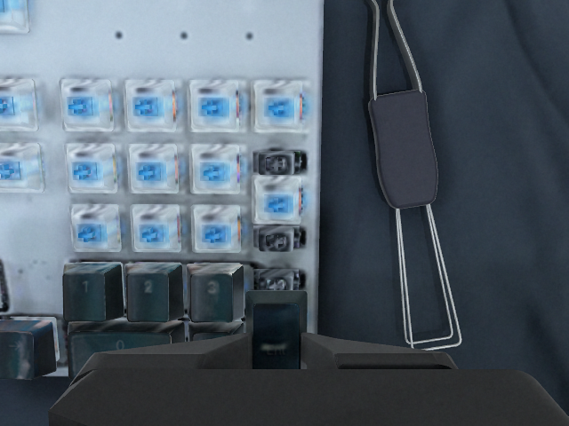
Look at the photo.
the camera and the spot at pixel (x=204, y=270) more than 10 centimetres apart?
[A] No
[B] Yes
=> B
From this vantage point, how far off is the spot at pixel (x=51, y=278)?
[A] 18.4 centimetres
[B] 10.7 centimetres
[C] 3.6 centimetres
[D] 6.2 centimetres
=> A
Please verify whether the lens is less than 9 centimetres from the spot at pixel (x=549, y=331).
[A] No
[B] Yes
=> A
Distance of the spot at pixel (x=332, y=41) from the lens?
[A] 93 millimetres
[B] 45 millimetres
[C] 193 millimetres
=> C
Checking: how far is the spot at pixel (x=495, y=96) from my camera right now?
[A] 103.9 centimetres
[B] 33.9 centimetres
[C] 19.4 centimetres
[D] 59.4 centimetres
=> C
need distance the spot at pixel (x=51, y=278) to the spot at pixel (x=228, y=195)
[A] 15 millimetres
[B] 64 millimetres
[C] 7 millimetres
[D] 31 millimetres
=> B
